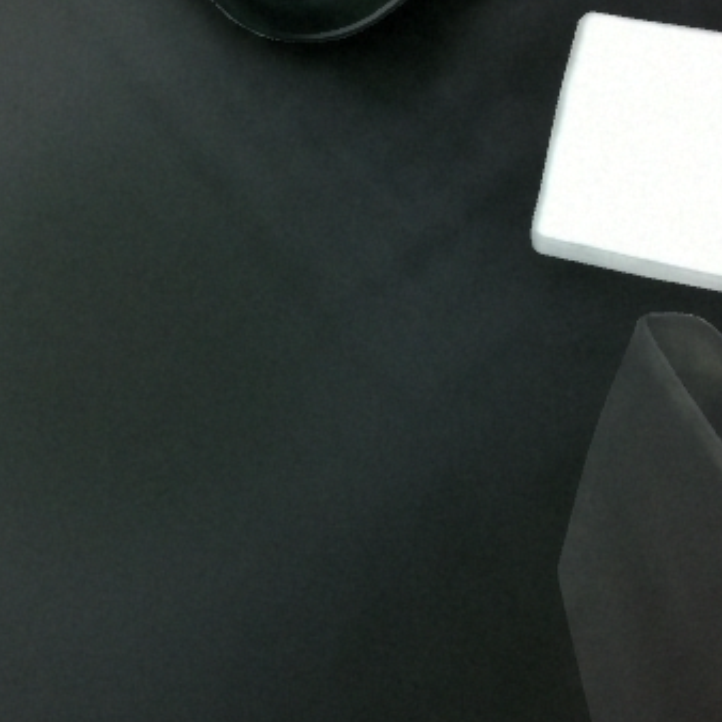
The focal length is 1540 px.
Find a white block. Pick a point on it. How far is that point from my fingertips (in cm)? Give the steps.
Where the fingertips would meet: pixel (134, 428), depth ~ 10.2 cm
White block: pixel (633, 167), depth ~ 20.9 cm
Ahead = object depth - fingertip depth = 20.9 - 10.2 = 10.7 cm
Right of the fingertips ~ 6.8 cm
Down from the fingertips ~ -2.8 cm
Total distance = sqrt(ahead**2 + right**2 + down**2) = sqrt(10.7**2 + 6.8**2 + (-2.8)**2) = 13.0 cm
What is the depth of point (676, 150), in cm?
20.7
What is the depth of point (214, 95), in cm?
25.2
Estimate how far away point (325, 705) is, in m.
0.241
